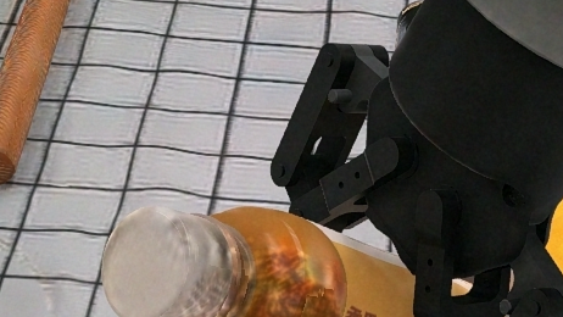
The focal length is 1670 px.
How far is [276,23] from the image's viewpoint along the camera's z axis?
102.0 centimetres

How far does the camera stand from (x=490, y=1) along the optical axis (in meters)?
0.492

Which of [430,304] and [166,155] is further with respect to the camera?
[166,155]

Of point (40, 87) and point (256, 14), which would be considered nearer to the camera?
point (40, 87)

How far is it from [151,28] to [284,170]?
415 mm

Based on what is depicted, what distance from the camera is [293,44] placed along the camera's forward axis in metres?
1.002

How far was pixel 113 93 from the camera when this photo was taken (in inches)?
37.55

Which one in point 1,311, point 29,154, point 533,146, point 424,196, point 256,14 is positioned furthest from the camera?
point 256,14

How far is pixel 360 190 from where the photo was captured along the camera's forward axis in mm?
573

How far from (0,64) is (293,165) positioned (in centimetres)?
40.5

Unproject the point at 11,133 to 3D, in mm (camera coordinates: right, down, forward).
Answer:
(-141, -13, 882)

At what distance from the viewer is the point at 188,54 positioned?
38.89 inches

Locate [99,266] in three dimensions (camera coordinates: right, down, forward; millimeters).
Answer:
(-90, 53, 832)

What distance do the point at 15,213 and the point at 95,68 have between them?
136 mm

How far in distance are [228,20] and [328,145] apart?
0.411m

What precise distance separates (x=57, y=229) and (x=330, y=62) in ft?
0.994

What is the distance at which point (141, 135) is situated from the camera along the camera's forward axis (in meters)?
0.920

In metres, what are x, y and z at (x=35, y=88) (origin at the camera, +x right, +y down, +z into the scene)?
(-0.134, -0.038, 0.925)

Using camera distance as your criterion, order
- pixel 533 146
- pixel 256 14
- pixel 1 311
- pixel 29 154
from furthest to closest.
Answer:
pixel 256 14
pixel 29 154
pixel 1 311
pixel 533 146

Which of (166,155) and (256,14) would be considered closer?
(166,155)

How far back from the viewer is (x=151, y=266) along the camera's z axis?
515 mm

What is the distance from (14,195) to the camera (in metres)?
0.876

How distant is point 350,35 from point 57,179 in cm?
21.7
